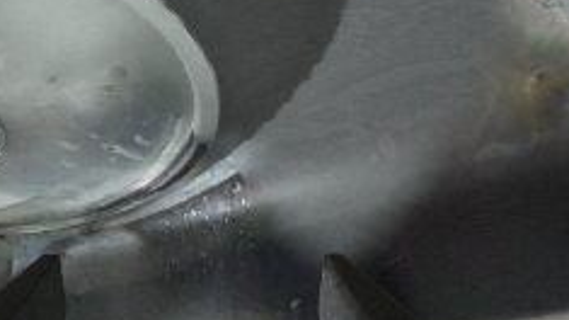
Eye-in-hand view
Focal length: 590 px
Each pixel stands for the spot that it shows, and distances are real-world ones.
1. I'd like to know the distance between the spot at pixel 61,204 and the spot at pixel 141,124.
Going straight from the spot at pixel 61,204 to the spot at pixel 141,124 covers 123 millimeters.
2. I'd like to know the distance between the spot at pixel 207,66 and the spot at pixel 134,185.
Going straight from the spot at pixel 207,66 to the spot at pixel 134,185 covers 146 millimeters.
3. I'd like to know the distance between the spot at pixel 151,37 and the spot at pixel 187,153.
Going straight from the spot at pixel 151,37 to the spot at pixel 187,153 covers 106 millimeters.
4. Depth of the spot at pixel 187,153 from the viewer?
From the viewpoint of this photo, the spot at pixel 187,153 is 352 millimeters away.
5. What's the range from the camera to the spot at pixel 134,185?
Judging by eye, the spot at pixel 134,185 is 392 millimeters from the camera.
6. What's the camera depth reading for the spot at pixel 129,156?
The photo places the spot at pixel 129,156 at a depth of 348 millimeters.
7. Is the spot at pixel 61,204 farther from the camera than the spot at pixel 207,66, or is it the other way around?
In terms of distance to the camera, between the spot at pixel 61,204 and the spot at pixel 207,66 the larger belongs to the spot at pixel 61,204.
